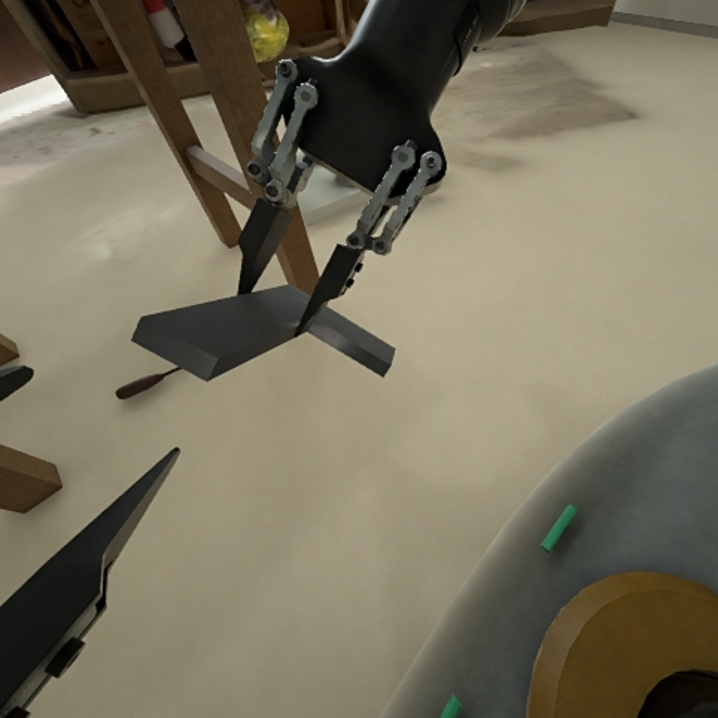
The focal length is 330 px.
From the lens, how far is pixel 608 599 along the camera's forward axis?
0.09 m

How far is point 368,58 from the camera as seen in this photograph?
0.13 meters

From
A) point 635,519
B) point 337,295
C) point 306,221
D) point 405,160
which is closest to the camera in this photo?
point 635,519

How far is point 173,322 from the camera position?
12.9 centimetres

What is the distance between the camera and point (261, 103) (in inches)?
11.18

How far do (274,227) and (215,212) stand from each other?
18.73 inches

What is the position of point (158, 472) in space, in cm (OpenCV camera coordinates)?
(-5.4, 2.9, 10.4)

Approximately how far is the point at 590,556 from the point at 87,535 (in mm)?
138

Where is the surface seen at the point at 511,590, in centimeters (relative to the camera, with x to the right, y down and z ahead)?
(5.6, 7.9, 11.9)

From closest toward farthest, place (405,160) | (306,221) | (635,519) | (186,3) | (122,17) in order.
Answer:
(635,519) < (405,160) < (186,3) < (122,17) < (306,221)

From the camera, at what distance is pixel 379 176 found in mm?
151

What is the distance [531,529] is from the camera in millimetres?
138

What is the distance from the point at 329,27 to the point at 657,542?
178.2cm

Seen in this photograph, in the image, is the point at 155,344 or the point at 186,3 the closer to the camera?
the point at 155,344

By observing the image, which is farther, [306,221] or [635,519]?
[306,221]

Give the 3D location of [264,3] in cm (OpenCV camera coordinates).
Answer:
(-32.7, -129.4, 108.4)

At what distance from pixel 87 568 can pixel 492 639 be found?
11.3 centimetres

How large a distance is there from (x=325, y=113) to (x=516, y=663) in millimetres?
218

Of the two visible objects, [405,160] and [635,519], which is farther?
[405,160]

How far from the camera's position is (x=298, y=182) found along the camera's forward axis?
0.17m

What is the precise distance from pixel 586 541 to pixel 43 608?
5.55 inches

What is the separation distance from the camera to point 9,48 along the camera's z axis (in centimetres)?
116.4

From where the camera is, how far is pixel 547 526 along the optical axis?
0.13 meters
